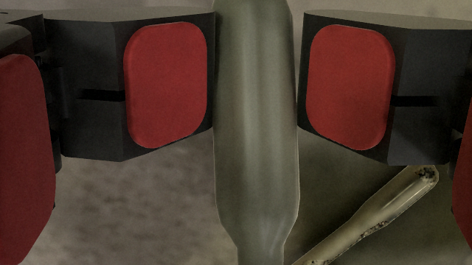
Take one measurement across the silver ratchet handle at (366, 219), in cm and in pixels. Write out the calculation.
True span ≈ 1.6 cm
Opposite edges: (358, 209), (376, 231)
Span in pixels = √((376 − 358)² + (231 − 209)²) = 28 px
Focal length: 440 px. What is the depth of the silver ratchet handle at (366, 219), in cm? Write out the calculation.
Depth = focal length × true span / span in pixels = 440 × 1.6 / 28 = 25.1 cm
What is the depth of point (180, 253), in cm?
27.9
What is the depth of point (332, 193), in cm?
26.7
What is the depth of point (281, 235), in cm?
14.2
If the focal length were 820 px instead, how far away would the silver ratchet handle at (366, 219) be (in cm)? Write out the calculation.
Depth = focal length × true span / span in pixels = 820 × 1.6 / 28 = 46.9 cm
